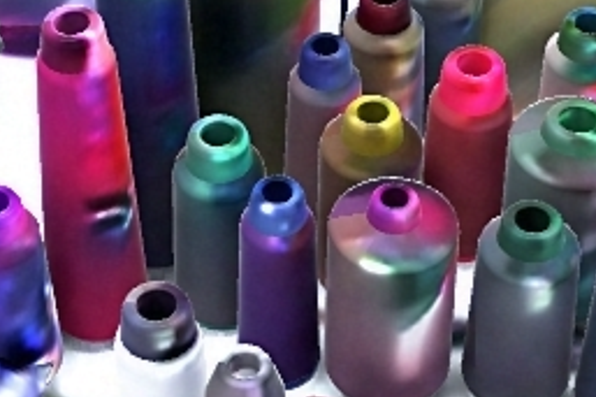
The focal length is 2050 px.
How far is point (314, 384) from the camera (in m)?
0.918
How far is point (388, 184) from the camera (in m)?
0.852
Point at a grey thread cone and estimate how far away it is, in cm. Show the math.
Pixel: (504, 367)
Opposite edges: (471, 302), (574, 312)
Apparent span = √((574 - 471)² + (312 - 302)²) = 103 px
Real span ≈ 4.3 cm
Depth = focal length × real span / apparent span = 2050 × 4.3 / 103 = 85.6 cm
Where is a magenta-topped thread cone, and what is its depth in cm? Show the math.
Pixel: (411, 228)
Opposite edges: (325, 291), (454, 295)
Apparent span = √((454 - 325)² + (295 - 291)²) = 129 px
Real span ≈ 5.5 cm
Depth = focal length × real span / apparent span = 2050 × 5.5 / 129 = 87.4 cm
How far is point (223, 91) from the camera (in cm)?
94.5
